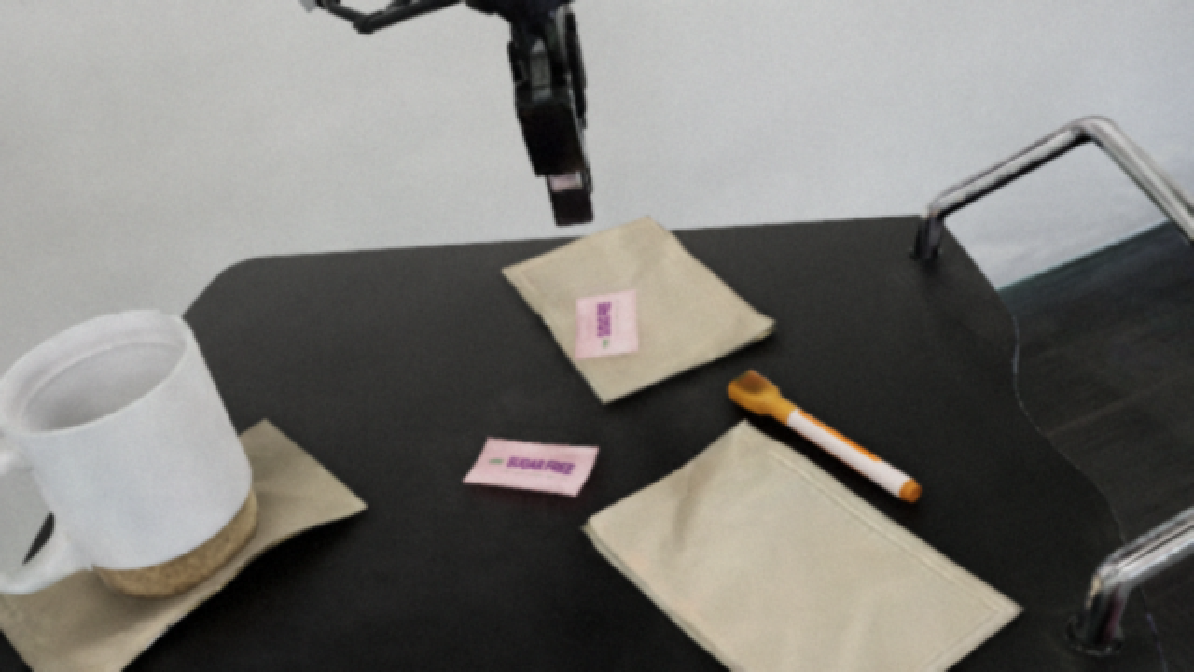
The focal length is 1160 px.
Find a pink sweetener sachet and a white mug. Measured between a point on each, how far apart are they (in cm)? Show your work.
Pink sweetener sachet: at (612, 314), depth: about 67.8 cm
White mug: at (90, 419), depth: about 56.0 cm
Gap in the image plane: about 25.9 cm
Depth gap = 67.8 - 56.0 = 11.8 cm
Total distance = sqrt(gap in the image plane^2 + depth gap^2) = sqrt(25.9^2 + 11.8^2) = 28.5 cm
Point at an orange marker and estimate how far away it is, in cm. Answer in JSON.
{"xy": [805, 422], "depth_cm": 56.8}
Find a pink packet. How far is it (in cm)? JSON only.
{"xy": [521, 467], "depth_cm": 58.4}
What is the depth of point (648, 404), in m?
0.615
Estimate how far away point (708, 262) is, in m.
0.719
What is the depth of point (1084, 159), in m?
2.039
